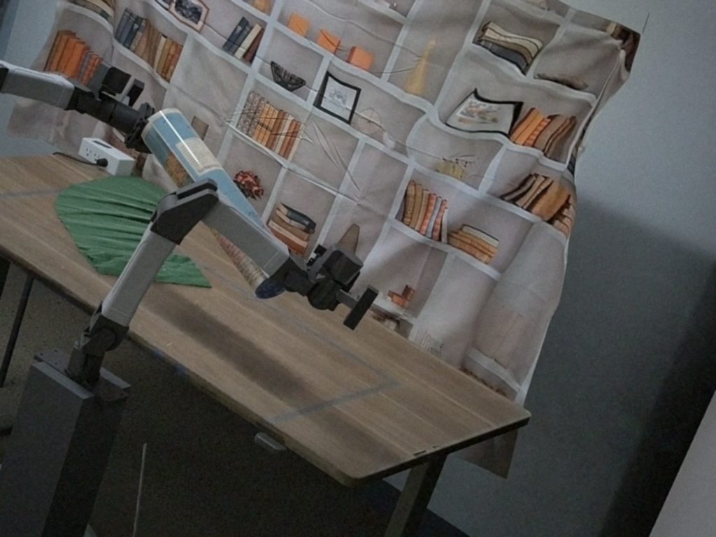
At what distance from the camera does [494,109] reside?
365.0cm

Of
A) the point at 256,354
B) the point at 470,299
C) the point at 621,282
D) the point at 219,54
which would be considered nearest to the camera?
the point at 256,354

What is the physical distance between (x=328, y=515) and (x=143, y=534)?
659 mm

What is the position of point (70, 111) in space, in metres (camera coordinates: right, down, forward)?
(-0.786, -0.429, 4.313)

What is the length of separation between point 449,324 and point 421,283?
0.428ft

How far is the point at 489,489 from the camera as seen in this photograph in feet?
15.17

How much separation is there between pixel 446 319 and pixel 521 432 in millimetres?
888

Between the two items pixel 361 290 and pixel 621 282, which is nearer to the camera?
pixel 361 290

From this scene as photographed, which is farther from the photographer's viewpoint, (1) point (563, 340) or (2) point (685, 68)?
(1) point (563, 340)

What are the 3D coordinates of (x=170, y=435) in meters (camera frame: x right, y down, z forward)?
(-0.575, 0.511, 4.835)

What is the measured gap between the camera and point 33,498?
3.06m

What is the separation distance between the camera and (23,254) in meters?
3.50

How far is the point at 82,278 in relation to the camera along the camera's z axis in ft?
11.43

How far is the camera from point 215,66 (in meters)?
4.06

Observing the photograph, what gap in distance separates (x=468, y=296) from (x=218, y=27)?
0.97 m

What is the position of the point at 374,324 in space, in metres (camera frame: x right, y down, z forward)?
(0.040, 0.135, 3.822)

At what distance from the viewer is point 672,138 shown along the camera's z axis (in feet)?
13.80

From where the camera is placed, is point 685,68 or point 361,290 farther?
point 685,68

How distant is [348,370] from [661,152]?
1.22 m

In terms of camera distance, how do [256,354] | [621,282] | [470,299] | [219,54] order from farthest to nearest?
[621,282]
[219,54]
[470,299]
[256,354]

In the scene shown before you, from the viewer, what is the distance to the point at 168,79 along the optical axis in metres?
4.14

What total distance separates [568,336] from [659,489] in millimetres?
488

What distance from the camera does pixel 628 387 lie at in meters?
4.34
